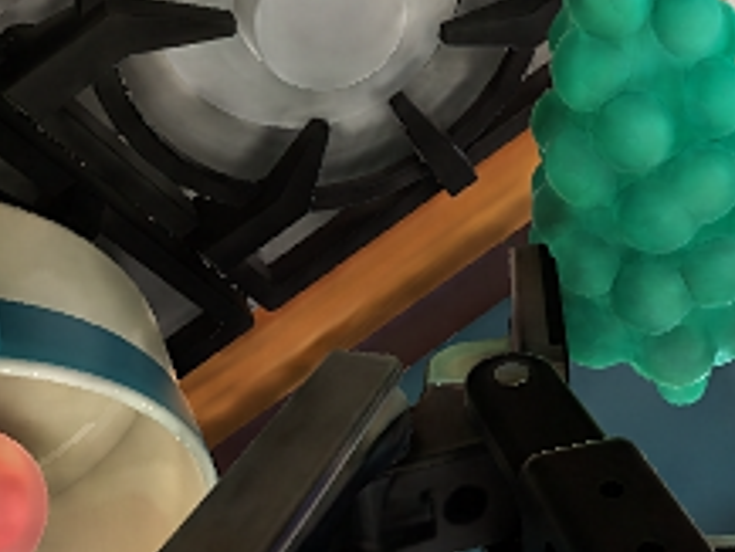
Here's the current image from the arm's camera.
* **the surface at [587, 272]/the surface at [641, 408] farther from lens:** The surface at [641, 408].
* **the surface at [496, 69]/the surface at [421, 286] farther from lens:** The surface at [421, 286].
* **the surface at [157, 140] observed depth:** 256 millimetres.
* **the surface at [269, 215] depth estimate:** 274 millimetres.
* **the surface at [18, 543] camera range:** 259 millimetres.
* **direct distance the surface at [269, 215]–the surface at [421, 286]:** 100 millimetres.
